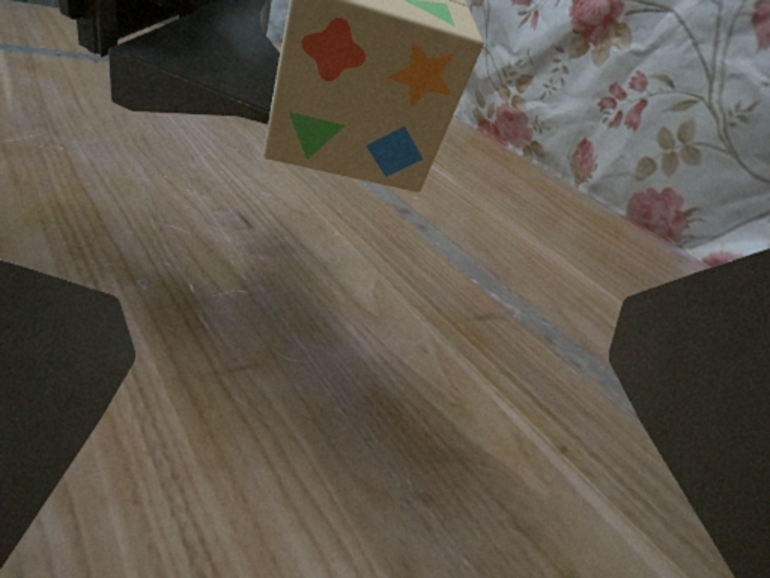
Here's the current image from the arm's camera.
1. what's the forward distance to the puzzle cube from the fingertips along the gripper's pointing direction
8.6cm
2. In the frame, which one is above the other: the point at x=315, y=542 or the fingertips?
the fingertips
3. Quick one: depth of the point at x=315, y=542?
19.0cm
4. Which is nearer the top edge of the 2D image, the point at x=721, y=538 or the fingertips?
the fingertips
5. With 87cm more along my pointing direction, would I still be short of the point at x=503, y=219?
nope
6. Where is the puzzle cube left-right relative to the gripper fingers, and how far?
0.9cm left
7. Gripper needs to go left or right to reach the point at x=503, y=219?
right
